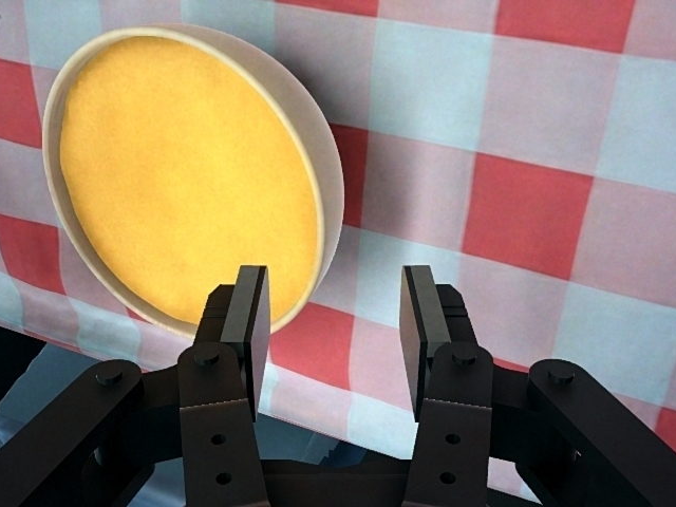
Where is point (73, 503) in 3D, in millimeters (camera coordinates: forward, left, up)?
(129, 46, -44)

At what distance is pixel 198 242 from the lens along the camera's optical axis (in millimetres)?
265

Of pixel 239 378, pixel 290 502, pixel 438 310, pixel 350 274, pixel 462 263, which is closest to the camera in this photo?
pixel 290 502

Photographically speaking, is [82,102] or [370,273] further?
[370,273]

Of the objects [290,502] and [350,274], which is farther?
[350,274]

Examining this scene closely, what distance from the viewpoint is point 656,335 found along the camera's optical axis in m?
0.257

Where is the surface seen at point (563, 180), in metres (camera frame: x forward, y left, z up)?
(0.248, -0.076, 0.025)

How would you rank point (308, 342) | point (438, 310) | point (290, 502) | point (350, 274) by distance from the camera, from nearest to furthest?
point (290, 502) → point (438, 310) → point (350, 274) → point (308, 342)

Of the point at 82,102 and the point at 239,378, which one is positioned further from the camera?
the point at 82,102

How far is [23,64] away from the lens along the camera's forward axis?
1.067 ft

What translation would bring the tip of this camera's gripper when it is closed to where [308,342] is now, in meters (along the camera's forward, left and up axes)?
(0.135, 0.012, -0.025)

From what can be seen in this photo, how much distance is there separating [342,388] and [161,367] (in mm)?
105

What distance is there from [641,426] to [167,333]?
10.66 inches

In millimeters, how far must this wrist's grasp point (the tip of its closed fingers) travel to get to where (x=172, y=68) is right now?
105

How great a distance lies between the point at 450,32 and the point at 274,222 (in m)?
0.085

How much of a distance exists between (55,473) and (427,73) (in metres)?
0.180

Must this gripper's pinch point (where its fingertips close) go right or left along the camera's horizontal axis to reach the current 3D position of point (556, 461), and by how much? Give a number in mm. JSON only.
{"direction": "right", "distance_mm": 44}

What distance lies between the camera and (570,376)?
0.142 meters

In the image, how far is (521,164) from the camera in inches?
9.93

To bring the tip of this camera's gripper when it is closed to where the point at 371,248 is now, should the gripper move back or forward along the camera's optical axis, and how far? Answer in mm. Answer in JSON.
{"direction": "forward", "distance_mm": 102}

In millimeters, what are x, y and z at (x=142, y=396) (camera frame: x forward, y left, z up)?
(145, 39, -28)

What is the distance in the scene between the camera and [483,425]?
12.5cm

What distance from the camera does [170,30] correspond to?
0.224 meters

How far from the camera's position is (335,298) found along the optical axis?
310 millimetres

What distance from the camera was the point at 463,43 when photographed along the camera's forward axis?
243mm

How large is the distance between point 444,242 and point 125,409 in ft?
0.533
